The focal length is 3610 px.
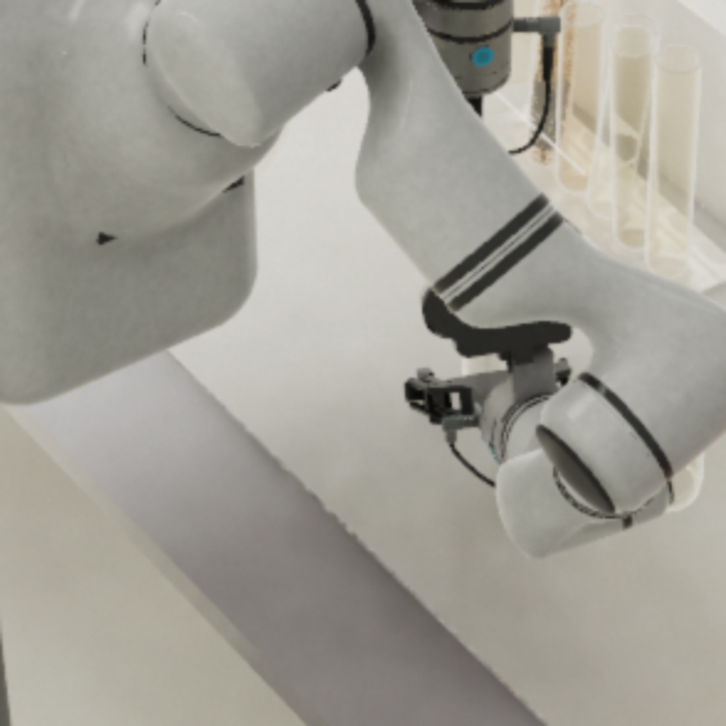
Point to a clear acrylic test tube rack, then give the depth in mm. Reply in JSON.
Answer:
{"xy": [709, 265], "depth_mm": 2386}

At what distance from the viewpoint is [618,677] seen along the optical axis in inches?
84.21

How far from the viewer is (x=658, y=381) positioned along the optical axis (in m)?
1.704

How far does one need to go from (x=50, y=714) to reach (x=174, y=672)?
11.7 cm

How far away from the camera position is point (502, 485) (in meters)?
1.923

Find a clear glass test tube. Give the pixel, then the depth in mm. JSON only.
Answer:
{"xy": [672, 176], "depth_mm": 2340}

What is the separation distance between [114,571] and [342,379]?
983mm

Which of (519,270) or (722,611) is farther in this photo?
(722,611)

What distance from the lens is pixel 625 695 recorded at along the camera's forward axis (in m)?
2.128

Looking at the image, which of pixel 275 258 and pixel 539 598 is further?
pixel 275 258

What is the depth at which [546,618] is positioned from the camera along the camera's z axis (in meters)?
2.177

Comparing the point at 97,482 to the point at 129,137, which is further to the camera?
the point at 97,482

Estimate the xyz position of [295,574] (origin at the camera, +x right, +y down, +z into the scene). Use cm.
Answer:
(-4.2, 12.9, 221.4)

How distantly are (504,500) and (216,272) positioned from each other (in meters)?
0.209

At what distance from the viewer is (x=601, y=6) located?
2.478 meters

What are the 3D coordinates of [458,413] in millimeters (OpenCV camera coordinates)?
(58, 31, 2201)

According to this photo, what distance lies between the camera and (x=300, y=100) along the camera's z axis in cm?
169.8

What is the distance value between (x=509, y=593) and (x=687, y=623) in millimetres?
110

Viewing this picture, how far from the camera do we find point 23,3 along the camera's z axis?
1.828 metres
